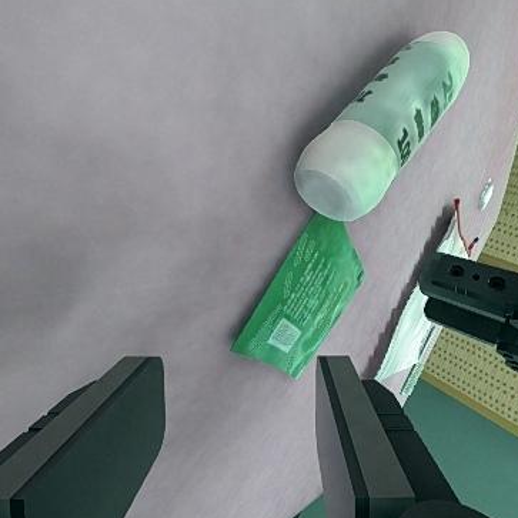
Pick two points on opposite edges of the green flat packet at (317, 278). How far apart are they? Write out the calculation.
True size ≈ 8.6 cm
Endpoints: (267, 363), (346, 232)
Size in the image = √((346 − 267)² + (363 − 232)²) = 153 px
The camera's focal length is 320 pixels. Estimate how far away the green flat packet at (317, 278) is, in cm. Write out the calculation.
Depth = focal length × true size / size in the image = 320 × 8.6 / 153 = 18.0 cm
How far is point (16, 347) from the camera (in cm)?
7.8
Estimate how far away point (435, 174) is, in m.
0.29
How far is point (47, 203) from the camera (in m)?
0.07
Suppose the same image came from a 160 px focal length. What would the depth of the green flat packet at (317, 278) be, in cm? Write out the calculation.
Depth = focal length × true size / size in the image = 160 × 8.6 / 153 = 9.0 cm
